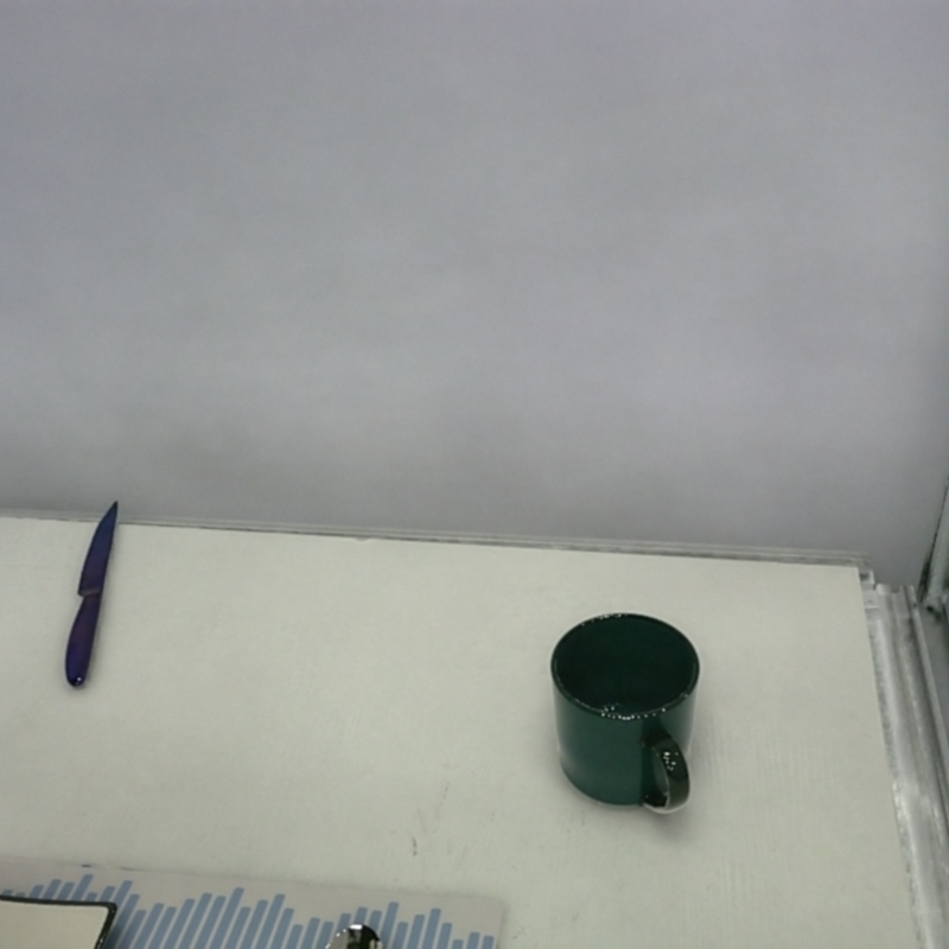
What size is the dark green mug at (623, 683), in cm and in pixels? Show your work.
Physical size: about 11.7 cm
Edges: (614, 805), (629, 613)
Size in the image = sqrt((629 - 614)^2 + (805 - 613)^2) = 193 px
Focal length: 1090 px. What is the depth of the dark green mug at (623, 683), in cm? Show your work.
Depth = focal length * physical size / size in the image = 1090 * 11.7 / 193 = 66.1 cm
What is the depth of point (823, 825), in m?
0.662
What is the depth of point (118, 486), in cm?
96.2
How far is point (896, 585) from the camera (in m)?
0.937
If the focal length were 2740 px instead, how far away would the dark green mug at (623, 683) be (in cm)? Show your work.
Depth = focal length * physical size / size in the image = 2740 * 11.7 / 193 = 166.1 cm
